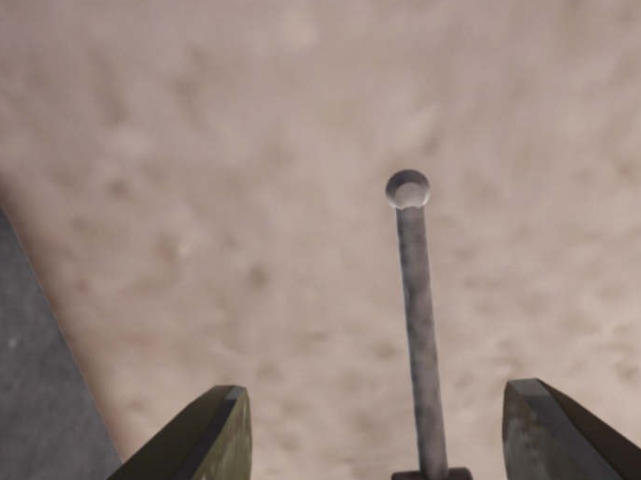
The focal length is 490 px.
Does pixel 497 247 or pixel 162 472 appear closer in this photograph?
pixel 162 472

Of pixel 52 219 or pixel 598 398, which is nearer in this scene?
pixel 52 219

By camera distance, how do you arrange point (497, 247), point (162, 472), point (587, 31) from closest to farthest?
point (162, 472) < point (587, 31) < point (497, 247)

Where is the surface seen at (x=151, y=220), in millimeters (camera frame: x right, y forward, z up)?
(-64, 194, 7)

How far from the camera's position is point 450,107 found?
0.17 meters

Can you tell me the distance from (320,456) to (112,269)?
13.4 cm

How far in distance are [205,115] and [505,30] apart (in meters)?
0.10

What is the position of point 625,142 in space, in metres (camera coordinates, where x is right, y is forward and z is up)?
(0.110, 0.170, 0.035)

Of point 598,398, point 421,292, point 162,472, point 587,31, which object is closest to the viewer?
point 162,472

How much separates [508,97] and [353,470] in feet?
0.63

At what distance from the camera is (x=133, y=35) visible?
167 mm

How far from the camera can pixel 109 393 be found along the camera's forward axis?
9.10 inches

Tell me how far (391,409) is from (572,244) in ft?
0.36

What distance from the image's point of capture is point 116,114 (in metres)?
0.18

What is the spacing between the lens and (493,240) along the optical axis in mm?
189

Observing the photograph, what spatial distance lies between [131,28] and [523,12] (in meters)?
0.13

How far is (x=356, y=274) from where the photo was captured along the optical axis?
19.8cm

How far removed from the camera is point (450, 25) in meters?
0.16

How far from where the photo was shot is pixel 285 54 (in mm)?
166

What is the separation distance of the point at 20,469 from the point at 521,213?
0.20 m

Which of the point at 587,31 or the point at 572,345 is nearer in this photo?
the point at 587,31

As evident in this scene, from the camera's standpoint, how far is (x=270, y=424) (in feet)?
0.77

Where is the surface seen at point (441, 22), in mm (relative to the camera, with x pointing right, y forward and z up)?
(40, 159, 70)
